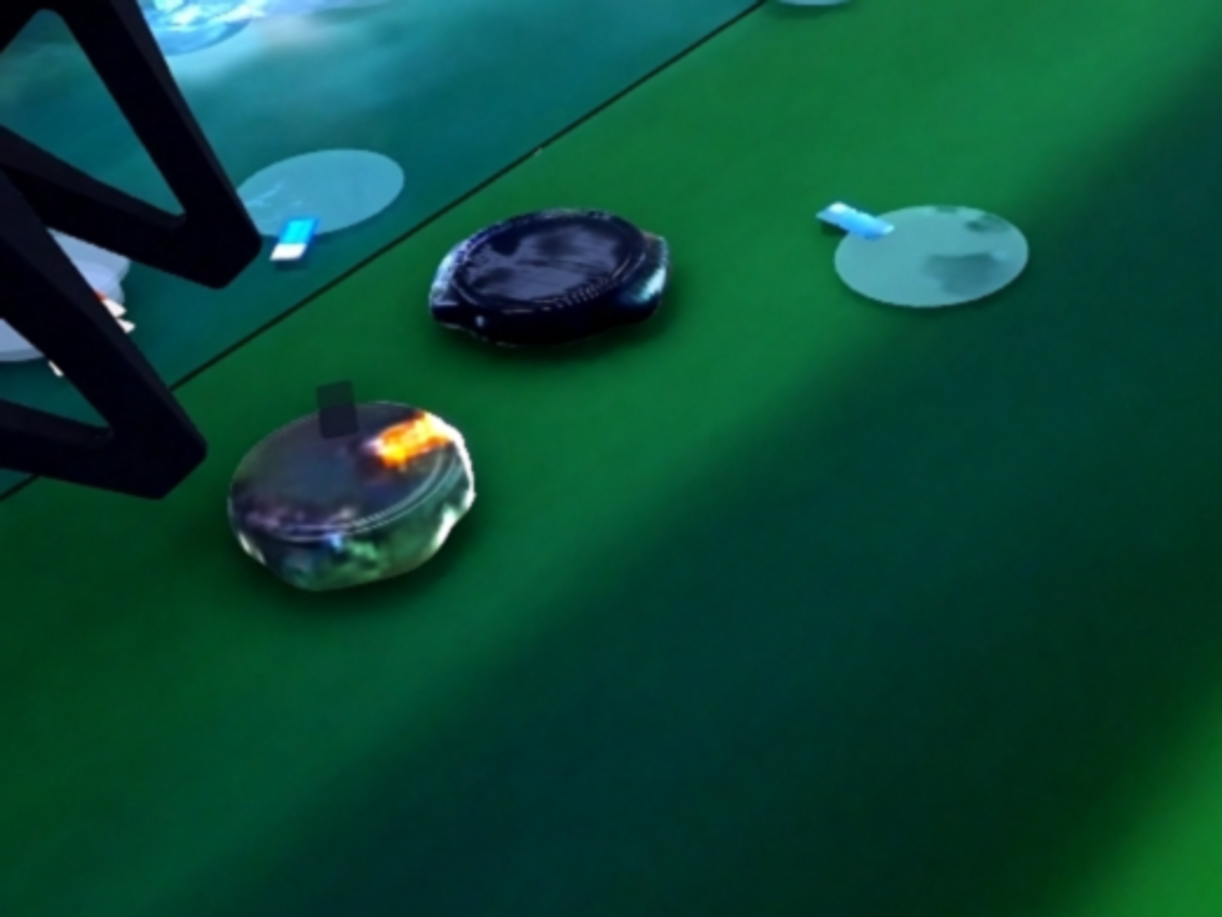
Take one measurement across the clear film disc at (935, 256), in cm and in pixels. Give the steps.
True size: about 4.4 cm
Edges: (835, 254), (1027, 258)
Size in the image = sqrt((1027 - 835)^2 + (258 - 254)^2) = 192 px
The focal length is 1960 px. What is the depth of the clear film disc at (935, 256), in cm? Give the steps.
Depth = focal length * true size / size in the image = 1960 * 4.4 / 192 = 44.9 cm
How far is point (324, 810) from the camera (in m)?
0.330
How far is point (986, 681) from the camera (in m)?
0.339
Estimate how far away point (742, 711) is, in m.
0.339
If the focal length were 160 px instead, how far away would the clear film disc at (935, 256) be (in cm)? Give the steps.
Depth = focal length * true size / size in the image = 160 * 4.4 / 192 = 3.7 cm
